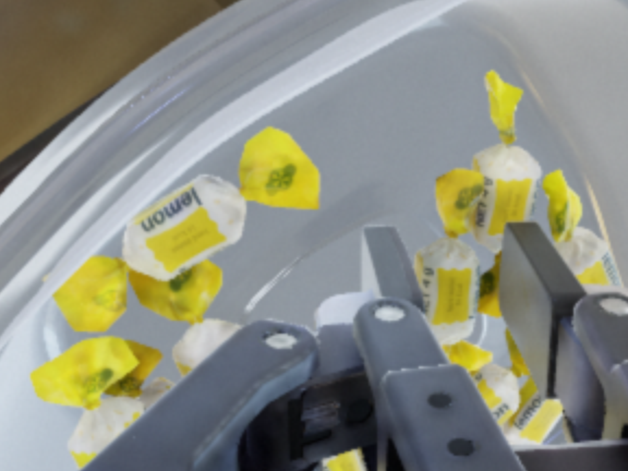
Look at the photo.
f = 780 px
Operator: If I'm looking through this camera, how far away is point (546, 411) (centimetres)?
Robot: 20.3
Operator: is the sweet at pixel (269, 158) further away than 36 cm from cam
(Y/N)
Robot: N.
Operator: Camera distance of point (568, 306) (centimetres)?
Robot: 13.4
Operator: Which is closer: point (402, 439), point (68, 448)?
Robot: point (402, 439)
